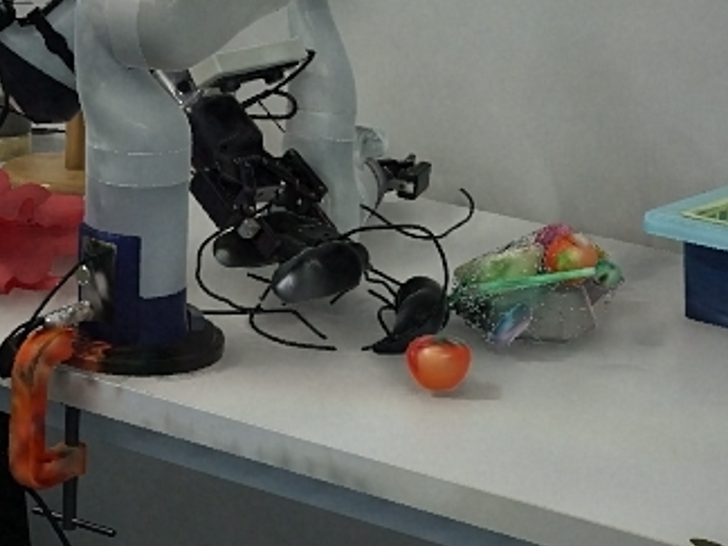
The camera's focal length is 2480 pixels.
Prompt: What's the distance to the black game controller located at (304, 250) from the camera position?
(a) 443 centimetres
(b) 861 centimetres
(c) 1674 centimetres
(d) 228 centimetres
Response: d

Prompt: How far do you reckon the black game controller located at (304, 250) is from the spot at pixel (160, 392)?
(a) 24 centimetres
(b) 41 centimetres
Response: a

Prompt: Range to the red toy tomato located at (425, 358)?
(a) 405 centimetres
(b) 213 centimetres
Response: b

